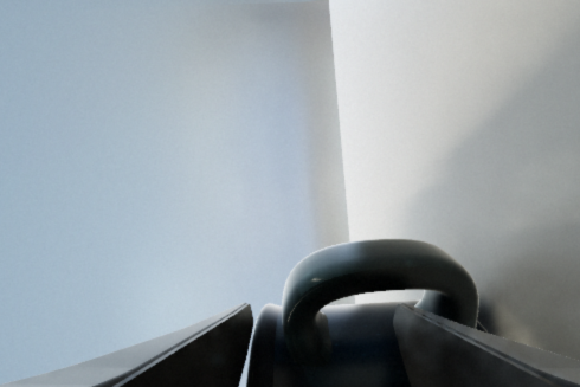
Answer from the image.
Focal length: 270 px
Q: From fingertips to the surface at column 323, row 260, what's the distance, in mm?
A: 21 millimeters.
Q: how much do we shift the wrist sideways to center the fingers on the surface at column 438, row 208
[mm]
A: 62 millimeters to the right.
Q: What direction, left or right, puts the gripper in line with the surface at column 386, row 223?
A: Right.
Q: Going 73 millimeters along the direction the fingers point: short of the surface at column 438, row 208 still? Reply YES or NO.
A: NO.
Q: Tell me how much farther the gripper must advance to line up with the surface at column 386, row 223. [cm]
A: 12.7 centimeters.
